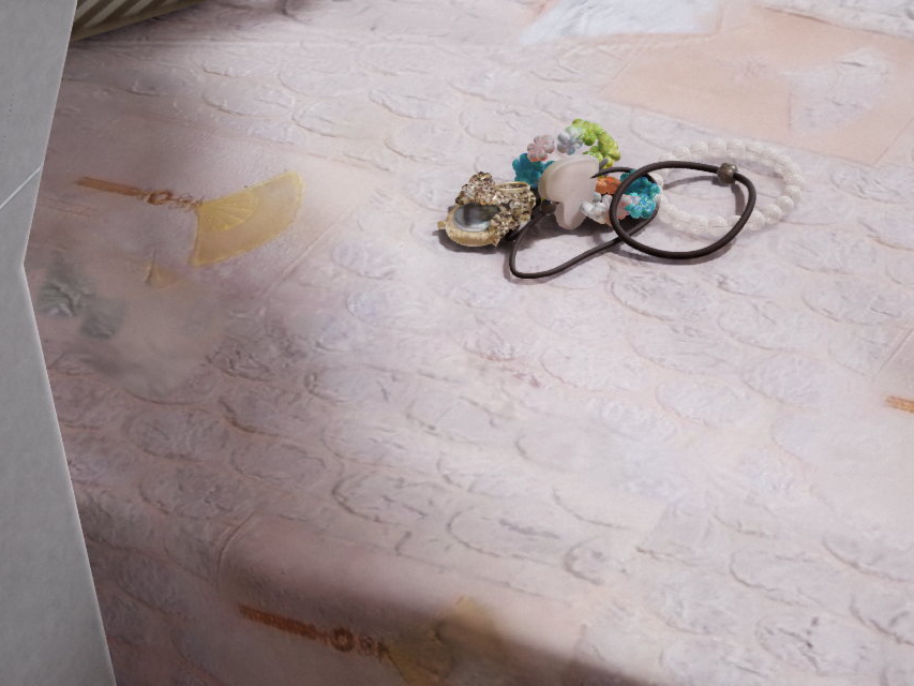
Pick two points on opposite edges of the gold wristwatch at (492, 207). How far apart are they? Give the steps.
Real size ≈ 3.4 cm
Endpoints: (466, 245), (511, 181)
Size in pixels = √((511 - 466)² + (245 - 181)²) = 78 px
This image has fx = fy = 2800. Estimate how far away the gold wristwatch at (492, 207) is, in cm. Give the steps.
Depth = focal length × real size / size in pixels = 2800 × 3.4 / 78 = 122.1 cm
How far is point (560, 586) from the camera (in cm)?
100.5
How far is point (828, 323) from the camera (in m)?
1.105
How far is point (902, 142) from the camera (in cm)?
119.5
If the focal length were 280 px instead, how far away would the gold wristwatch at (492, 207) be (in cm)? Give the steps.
Depth = focal length × real size / size in pixels = 280 × 3.4 / 78 = 12.2 cm
